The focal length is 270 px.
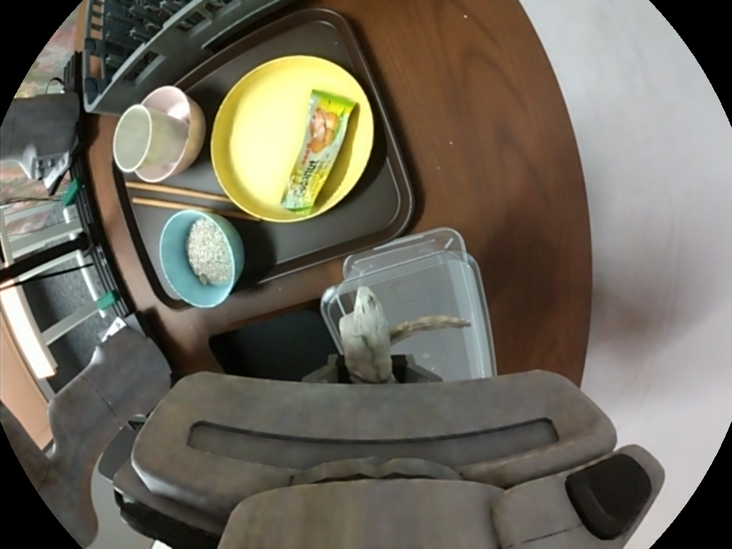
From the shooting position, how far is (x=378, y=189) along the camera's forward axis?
0.923 ft

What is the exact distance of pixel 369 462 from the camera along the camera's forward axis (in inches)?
2.39

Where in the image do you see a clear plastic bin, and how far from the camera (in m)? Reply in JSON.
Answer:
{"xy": [385, 266], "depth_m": 0.247}

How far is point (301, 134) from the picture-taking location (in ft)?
0.86

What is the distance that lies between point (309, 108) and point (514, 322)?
1.190 ft

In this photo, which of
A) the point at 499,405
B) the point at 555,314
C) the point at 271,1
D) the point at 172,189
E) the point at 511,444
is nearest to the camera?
the point at 511,444

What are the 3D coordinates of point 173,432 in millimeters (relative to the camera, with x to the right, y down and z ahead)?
(-74, 60, 73)

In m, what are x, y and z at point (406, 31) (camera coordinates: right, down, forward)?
(0.046, -0.275, 0.219)

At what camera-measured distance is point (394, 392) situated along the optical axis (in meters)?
0.11

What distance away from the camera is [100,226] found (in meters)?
0.32

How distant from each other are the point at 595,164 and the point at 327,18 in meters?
0.35

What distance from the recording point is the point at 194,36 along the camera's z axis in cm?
17.6

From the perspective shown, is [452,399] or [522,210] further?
[522,210]

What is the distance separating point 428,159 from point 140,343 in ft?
1.67

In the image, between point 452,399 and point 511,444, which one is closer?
point 511,444

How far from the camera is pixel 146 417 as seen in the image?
1152 millimetres

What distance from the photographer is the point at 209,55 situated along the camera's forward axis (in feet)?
0.74

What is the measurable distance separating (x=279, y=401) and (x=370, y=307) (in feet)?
0.19

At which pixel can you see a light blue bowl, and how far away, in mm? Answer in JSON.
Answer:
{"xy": [175, 243], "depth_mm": 294}

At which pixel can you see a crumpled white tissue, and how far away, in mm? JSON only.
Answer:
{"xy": [373, 354], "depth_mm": 133}
